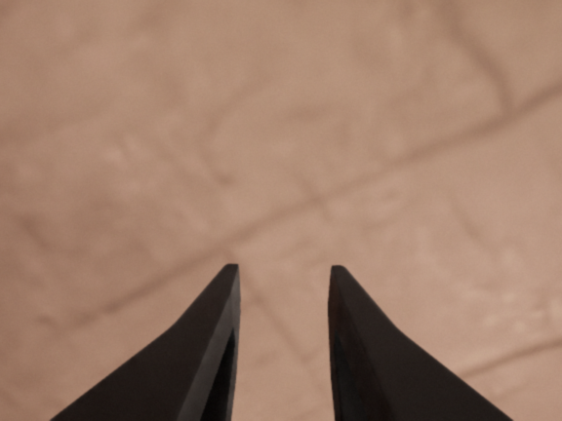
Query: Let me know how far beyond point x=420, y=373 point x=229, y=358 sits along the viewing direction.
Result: About 3.6 cm.
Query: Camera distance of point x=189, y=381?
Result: About 6.6 cm.
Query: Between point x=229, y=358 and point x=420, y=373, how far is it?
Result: About 4.8 cm.
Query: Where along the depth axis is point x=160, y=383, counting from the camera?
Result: About 6.5 cm.
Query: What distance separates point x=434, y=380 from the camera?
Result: About 6.7 cm.
